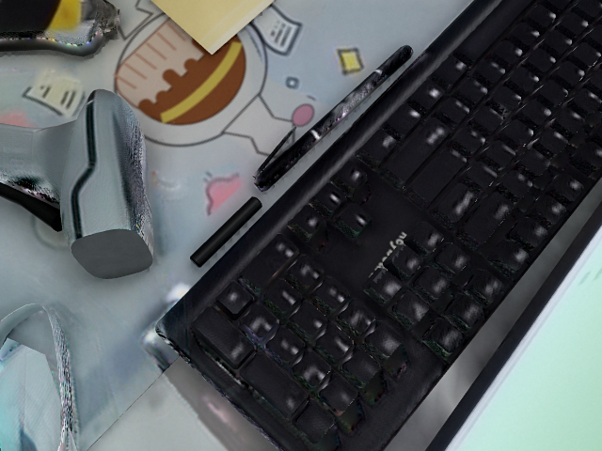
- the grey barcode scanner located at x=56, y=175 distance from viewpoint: 32.2cm
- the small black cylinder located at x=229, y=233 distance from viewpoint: 36.4cm
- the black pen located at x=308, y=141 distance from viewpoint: 38.3cm
